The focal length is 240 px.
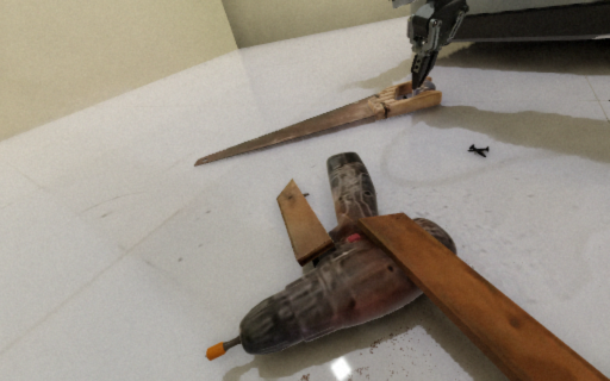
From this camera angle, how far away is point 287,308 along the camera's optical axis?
0.171 meters

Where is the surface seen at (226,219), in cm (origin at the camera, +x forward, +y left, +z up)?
(33.5, 10.8, -4.1)

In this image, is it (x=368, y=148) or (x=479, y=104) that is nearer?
(x=368, y=148)

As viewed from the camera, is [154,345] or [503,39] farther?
[503,39]

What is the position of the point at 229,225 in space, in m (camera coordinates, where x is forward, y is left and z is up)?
(0.324, 0.102, -0.047)

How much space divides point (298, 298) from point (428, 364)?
0.322ft

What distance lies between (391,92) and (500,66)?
0.907ft

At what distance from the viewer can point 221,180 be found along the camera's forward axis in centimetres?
42.4

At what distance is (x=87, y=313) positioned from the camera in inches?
10.31

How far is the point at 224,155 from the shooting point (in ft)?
1.613

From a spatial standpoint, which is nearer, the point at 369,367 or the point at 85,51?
the point at 369,367

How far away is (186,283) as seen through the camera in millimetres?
263

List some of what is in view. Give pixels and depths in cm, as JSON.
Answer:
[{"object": "cordless drill", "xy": [343, 276], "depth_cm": 17.4}, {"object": "light brown wood offcut", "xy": [302, 226], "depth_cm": 23.7}, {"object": "long brown wood strip", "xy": [470, 292], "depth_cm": 14.7}, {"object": "hand saw", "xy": [384, 106], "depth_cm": 45.3}]

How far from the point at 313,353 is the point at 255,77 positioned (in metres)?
1.096

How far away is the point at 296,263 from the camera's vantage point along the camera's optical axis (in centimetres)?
25.2

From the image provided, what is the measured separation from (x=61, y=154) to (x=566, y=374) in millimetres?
1171

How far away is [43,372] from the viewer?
221 mm

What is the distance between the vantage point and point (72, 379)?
210 millimetres
